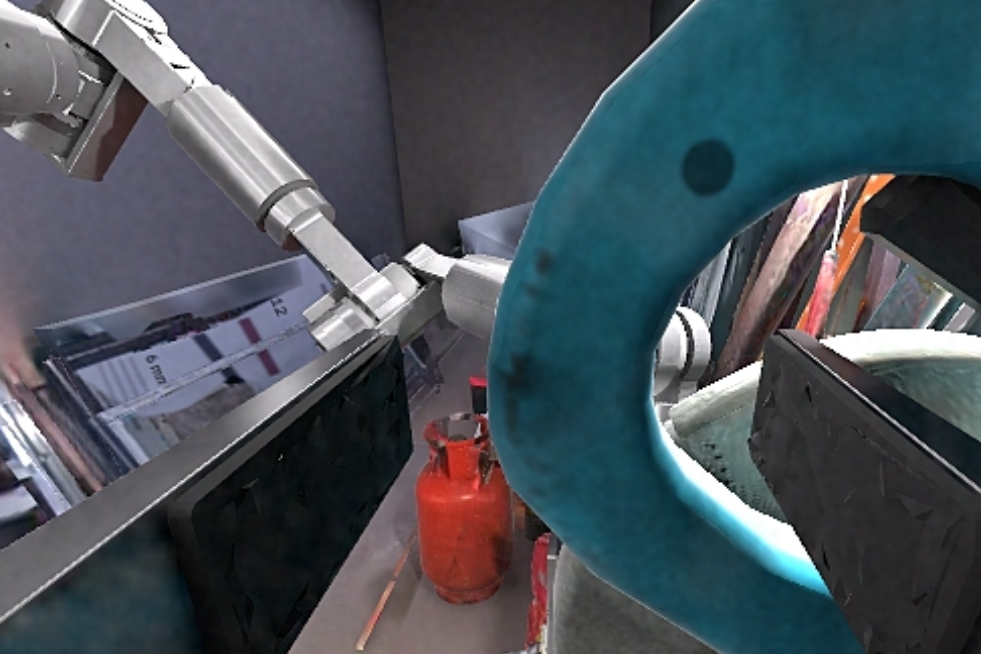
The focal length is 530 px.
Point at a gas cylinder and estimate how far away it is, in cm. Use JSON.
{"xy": [483, 539], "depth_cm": 157.7}
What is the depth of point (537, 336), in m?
0.098
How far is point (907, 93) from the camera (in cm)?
8.2
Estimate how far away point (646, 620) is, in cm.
21.1
